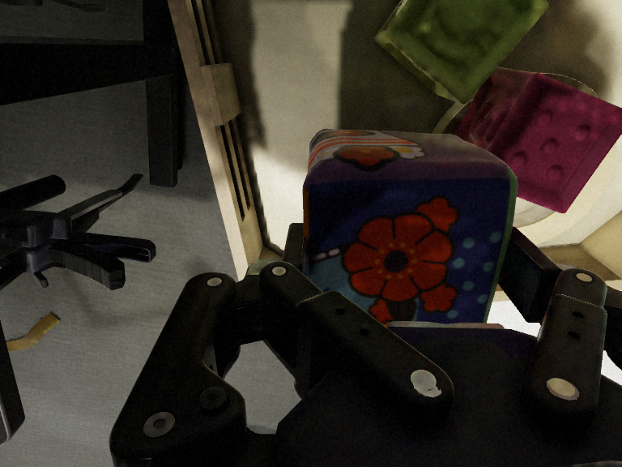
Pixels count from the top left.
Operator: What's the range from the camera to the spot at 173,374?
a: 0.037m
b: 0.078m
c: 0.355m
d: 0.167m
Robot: b
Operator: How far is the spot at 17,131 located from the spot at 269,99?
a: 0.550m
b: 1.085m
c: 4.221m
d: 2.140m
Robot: b
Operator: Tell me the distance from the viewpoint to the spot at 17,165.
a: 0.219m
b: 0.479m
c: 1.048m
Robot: c
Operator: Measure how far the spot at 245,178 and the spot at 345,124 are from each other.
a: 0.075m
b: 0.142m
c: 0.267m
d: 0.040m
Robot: a
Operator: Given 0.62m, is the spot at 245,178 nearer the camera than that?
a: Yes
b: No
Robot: a
